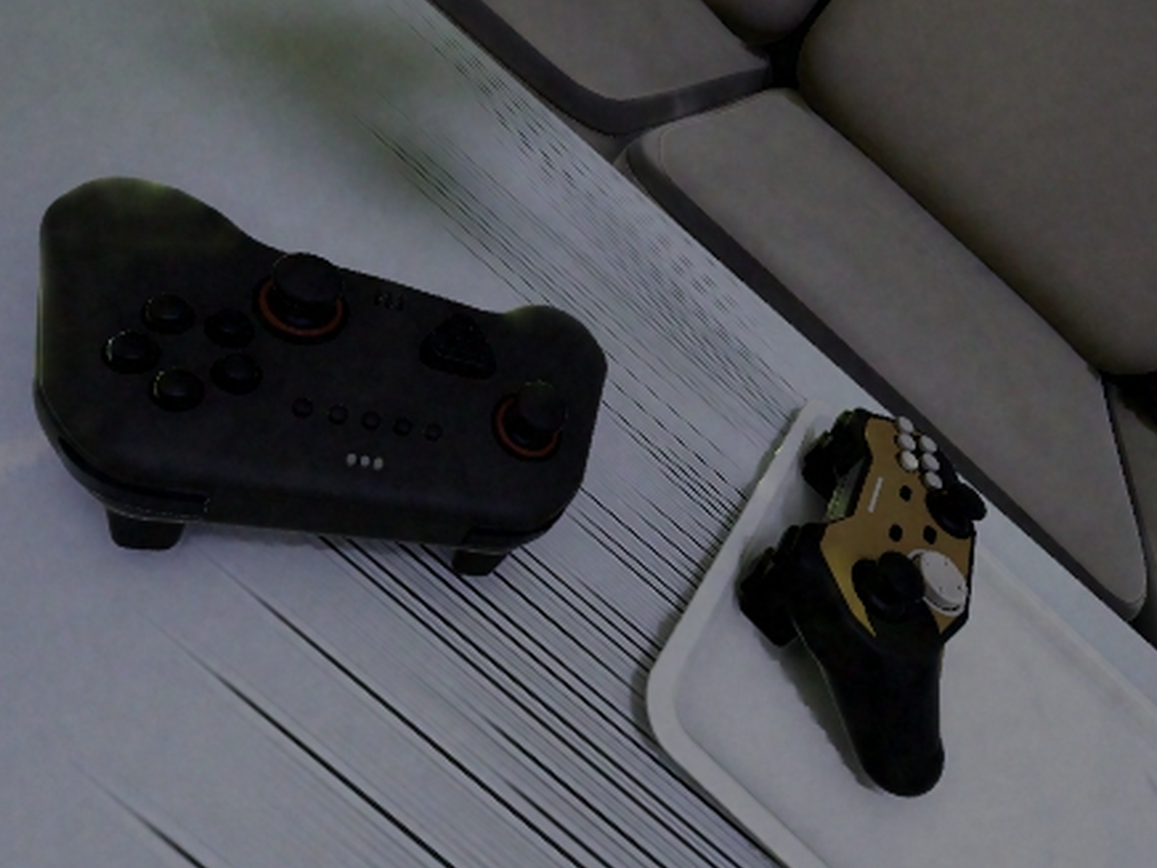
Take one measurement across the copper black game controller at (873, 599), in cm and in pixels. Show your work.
Physical size ≈ 8.1 cm
Edges: (743, 578), (968, 616)
Size in pixels = √((968 - 743)² + (616 - 578)²) = 228 px
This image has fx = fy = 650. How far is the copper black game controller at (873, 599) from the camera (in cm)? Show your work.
Distance = focal length · physical size / size in pixels = 650 · 8.1 / 228 = 23.1 cm
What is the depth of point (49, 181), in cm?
19.7
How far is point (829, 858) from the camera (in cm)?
20.4
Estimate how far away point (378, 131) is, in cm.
29.6
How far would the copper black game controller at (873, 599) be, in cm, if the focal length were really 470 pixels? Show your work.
Distance = focal length · physical size / size in pixels = 470 · 8.1 / 228 = 16.7 cm
